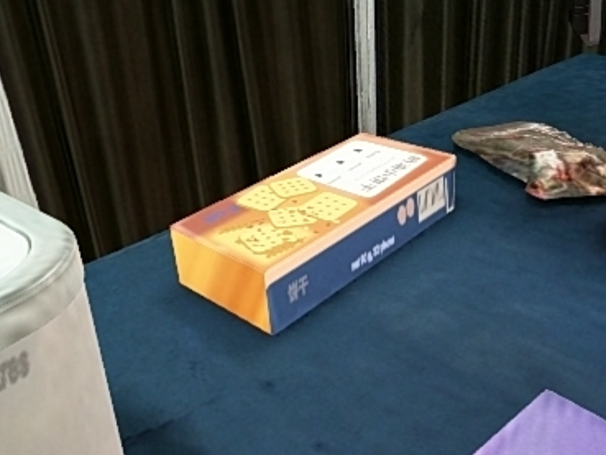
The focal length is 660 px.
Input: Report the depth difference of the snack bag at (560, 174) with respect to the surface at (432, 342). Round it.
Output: 15 cm.
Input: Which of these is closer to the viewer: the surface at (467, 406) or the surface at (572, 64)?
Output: The surface at (467, 406).
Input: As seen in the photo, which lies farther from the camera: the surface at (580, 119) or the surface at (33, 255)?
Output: The surface at (580, 119).
